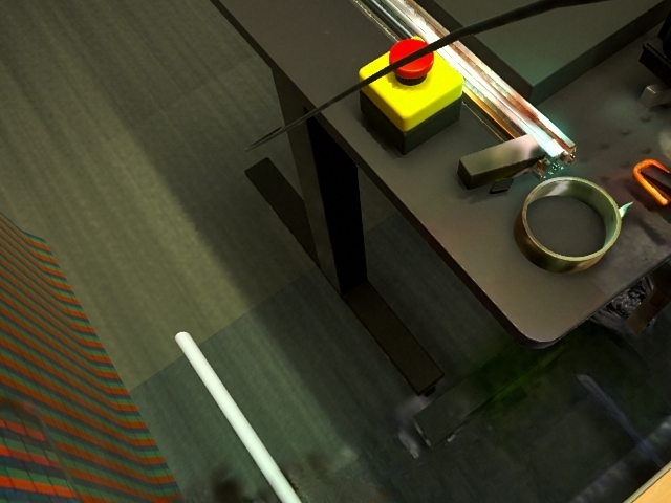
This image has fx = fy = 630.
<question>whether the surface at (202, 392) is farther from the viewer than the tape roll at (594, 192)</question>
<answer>Yes.</answer>
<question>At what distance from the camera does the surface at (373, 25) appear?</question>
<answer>Approximately 0.69 m.</answer>
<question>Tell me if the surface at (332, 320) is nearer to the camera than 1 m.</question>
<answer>No.</answer>
